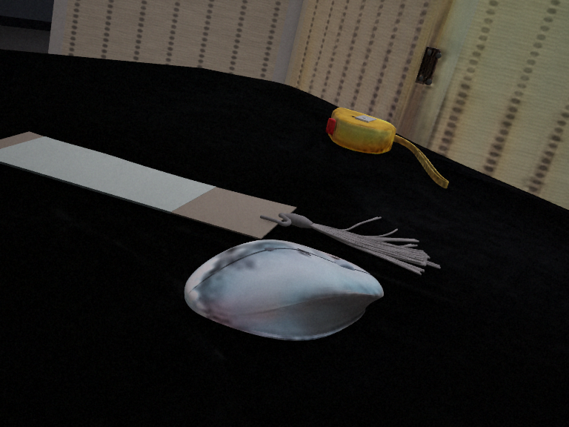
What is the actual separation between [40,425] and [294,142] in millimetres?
492

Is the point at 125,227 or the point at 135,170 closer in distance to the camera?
the point at 125,227

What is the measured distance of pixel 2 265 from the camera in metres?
0.315

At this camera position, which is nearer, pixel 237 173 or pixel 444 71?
pixel 237 173

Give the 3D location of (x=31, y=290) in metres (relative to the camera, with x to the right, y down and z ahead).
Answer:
(-0.116, 0.035, 0.299)

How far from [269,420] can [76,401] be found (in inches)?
2.82

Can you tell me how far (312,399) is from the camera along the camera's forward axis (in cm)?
26.8

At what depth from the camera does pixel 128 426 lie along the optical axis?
230 millimetres

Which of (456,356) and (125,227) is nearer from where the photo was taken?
(456,356)

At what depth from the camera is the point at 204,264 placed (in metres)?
0.323

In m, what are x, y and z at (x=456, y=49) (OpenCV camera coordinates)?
(0.229, -0.218, 0.866)

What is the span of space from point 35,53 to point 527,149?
26.04 inches

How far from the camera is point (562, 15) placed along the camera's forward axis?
83.7 cm

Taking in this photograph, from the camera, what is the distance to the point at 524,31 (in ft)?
2.786

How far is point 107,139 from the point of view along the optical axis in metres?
0.545

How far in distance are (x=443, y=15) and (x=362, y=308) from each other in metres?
0.633

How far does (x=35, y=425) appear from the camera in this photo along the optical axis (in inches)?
8.67
